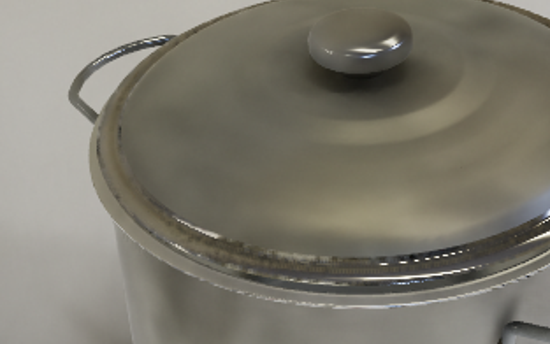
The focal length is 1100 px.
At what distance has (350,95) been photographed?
0.598 ft

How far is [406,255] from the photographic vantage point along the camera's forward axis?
0.521 feet

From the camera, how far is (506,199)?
16.3 cm

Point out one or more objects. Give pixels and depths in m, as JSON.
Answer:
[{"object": "lid", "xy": [519, 113], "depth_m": 0.177}]

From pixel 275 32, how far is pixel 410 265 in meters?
0.064

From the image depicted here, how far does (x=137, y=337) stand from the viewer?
0.198 metres

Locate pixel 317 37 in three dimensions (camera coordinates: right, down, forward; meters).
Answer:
(0.007, -0.023, 0.184)

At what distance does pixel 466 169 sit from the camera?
167 mm

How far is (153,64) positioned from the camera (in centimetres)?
21.2

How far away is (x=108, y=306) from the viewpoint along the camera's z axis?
0.259 meters

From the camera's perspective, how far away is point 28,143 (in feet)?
1.040

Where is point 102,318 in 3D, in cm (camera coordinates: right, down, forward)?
(-4.0, 3.3, 25.6)
